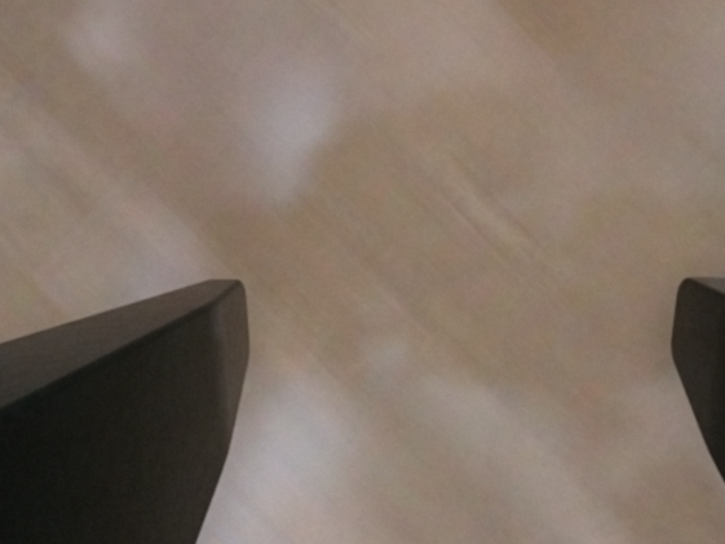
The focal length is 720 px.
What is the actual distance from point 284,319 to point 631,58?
0.074 m

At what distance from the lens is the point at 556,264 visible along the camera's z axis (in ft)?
0.398

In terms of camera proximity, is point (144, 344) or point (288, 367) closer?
point (144, 344)

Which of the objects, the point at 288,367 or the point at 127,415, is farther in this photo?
the point at 288,367

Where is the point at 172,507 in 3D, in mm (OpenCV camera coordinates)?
(-17, 21, 66)

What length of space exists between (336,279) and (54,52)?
63 mm

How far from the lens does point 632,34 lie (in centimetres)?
11.5

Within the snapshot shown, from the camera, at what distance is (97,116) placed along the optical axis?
0.129 meters

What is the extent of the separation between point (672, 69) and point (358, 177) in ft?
0.182

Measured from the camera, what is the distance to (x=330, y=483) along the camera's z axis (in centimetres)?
13.1

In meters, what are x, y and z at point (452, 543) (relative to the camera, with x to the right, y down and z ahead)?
(0.016, 0.049, 0.130)

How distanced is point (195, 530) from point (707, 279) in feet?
0.202

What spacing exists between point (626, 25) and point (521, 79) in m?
0.019

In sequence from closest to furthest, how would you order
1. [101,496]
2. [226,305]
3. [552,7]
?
[101,496]
[226,305]
[552,7]

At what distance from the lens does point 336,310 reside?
0.417 feet

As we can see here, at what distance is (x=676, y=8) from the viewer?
11.4cm

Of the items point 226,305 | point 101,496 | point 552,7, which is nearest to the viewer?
point 101,496

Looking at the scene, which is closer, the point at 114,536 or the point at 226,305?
the point at 114,536

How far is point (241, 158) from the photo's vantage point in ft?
0.414

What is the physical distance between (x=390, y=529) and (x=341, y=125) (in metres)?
0.072

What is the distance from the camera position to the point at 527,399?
4.91 inches

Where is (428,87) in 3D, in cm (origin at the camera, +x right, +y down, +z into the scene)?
(1.1, -3.1, 12.1)

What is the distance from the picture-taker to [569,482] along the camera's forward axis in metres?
0.126
